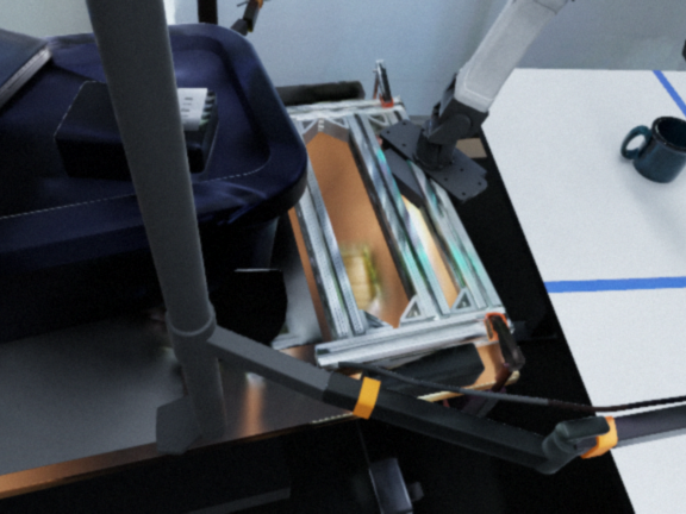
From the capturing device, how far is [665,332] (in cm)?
93.2

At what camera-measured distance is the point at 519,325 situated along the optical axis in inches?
70.26

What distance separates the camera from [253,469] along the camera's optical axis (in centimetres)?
126.5

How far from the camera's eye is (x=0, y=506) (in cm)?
117.3

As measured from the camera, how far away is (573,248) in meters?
1.024

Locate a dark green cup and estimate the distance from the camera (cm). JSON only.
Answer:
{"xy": [678, 149], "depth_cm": 107.8}

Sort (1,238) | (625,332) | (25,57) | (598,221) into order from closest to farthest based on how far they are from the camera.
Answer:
(1,238) → (25,57) → (625,332) → (598,221)

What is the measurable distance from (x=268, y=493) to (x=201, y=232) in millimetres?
819

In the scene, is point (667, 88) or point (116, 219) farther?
point (667, 88)

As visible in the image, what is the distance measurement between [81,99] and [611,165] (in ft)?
3.248

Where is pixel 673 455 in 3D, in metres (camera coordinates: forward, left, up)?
(0.805, -0.465, -0.279)

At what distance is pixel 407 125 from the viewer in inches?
40.23

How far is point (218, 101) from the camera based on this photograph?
0.767 metres

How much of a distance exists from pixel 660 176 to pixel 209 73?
2.907 feet

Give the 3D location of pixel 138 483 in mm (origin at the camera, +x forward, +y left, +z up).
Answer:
(1224, 432, -480)

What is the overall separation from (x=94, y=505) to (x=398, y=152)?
93.9 centimetres

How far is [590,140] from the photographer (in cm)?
121.5

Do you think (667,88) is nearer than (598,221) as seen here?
No
